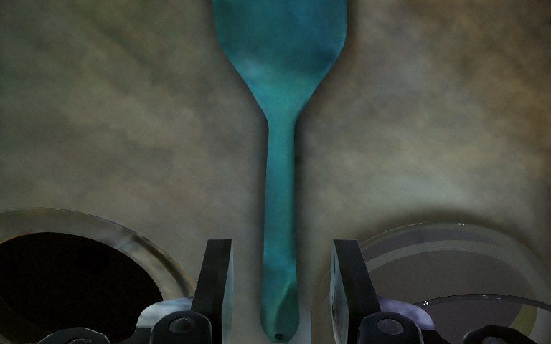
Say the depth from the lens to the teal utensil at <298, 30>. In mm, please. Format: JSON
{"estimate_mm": 153}
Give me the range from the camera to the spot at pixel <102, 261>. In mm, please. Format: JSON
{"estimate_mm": 270}
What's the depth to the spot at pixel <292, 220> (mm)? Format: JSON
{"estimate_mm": 183}
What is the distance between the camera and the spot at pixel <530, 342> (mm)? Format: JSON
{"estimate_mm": 96}
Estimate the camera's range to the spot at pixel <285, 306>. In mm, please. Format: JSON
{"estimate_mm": 209}
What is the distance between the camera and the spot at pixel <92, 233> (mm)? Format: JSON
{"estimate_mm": 206}
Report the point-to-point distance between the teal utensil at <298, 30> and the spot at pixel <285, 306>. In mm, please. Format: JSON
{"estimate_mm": 113}
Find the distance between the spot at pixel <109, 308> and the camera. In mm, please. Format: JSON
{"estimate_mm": 266}
